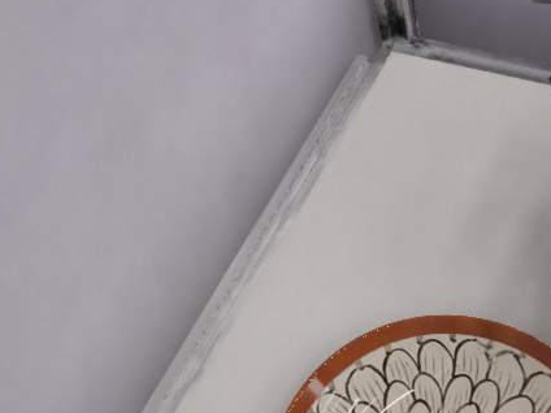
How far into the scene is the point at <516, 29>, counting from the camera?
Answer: 780 mm
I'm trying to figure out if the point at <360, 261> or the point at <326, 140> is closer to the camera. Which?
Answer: the point at <360, 261>
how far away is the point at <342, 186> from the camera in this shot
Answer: 696 mm
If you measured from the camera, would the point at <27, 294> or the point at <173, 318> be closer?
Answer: the point at <27, 294>
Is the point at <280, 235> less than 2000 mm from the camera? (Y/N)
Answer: Y
